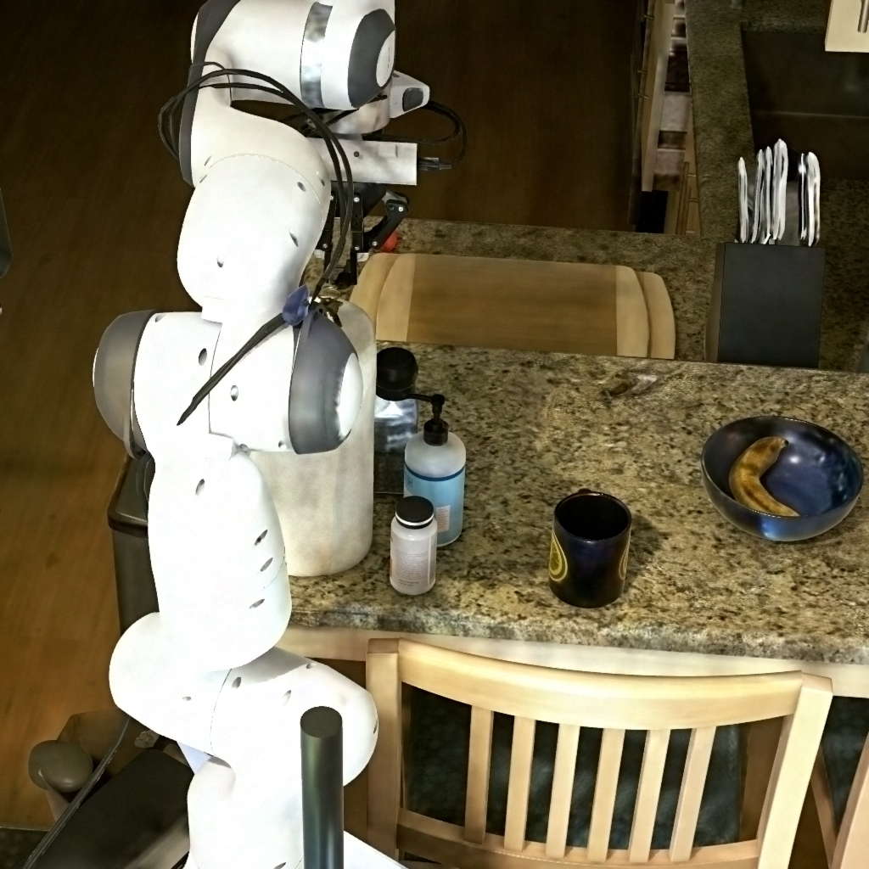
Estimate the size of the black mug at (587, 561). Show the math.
Actual size ≈ 12.7 cm
Opposite edges: (582, 608), (595, 491)
Size in pixels = √((595 - 582)² + (608 - 491)²) = 118 px
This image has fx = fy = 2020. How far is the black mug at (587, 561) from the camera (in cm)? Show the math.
Distance from the camera = focal length · actual size / size in pixels = 2020 · 12.7 / 118 = 217.4 cm
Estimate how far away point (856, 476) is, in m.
2.289
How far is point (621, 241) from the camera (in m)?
2.965
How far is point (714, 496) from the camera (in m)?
2.255
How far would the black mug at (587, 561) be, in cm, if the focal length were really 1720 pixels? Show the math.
Distance from the camera = focal length · actual size / size in pixels = 1720 · 12.7 / 118 = 185.1 cm
